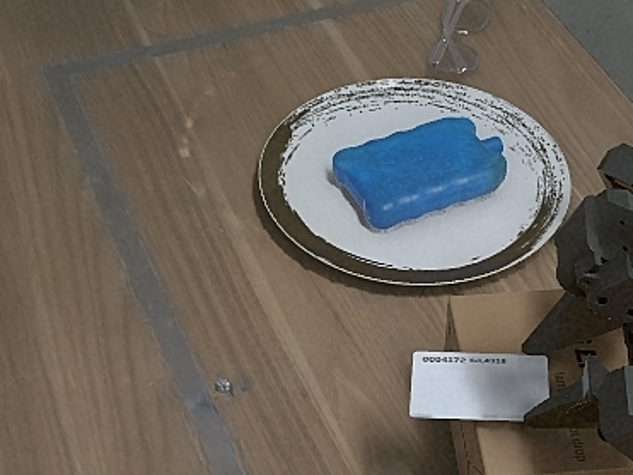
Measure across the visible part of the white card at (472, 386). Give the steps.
Physical size ~ 8.6 cm
Endpoints: (411, 384), (549, 389)
Size in pixels = sqrt((549 - 411)**2 + (389 - 384)**2) = 138 px
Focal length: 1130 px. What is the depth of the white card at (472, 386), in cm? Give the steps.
Depth = focal length * physical size / size in pixels = 1130 * 8.6 / 138 = 70.4 cm
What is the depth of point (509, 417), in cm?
68.9
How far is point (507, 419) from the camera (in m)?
0.69
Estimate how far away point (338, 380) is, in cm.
82.7
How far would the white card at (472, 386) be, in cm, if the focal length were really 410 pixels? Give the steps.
Depth = focal length * physical size / size in pixels = 410 * 8.6 / 138 = 25.6 cm
